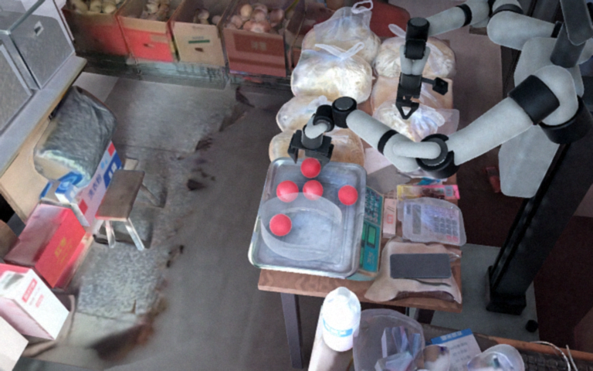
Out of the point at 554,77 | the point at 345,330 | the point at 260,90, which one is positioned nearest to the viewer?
the point at 554,77

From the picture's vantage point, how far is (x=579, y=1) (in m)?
1.09

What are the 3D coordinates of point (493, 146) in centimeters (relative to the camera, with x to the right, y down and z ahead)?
(41.3, -8.2, 110.4)

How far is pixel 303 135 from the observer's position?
4.640 feet

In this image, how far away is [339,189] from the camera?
153.2 centimetres

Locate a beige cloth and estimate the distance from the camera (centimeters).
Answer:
[434, 289], 137.3 centimeters

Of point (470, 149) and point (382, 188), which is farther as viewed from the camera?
point (382, 188)

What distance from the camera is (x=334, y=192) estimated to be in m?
1.53

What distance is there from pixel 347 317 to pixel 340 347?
141mm

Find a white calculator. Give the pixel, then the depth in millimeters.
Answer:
(421, 220), 1534 millimeters

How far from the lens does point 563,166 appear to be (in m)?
1.38

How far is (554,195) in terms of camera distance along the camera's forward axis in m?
1.47

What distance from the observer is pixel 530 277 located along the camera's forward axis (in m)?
1.81

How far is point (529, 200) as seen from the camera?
1.58 metres

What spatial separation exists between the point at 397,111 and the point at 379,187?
0.910ft

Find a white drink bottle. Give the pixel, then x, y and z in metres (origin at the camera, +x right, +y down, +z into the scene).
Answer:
[349, 313], at (0.111, 0.269, 1.108)

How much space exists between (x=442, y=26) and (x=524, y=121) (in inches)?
21.89

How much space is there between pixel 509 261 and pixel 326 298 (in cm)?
91.8

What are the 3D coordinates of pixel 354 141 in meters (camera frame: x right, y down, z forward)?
(0.186, -0.141, 1.675)

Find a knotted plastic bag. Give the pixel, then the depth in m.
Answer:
[354, 77], 1.850 m

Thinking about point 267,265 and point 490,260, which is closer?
point 267,265
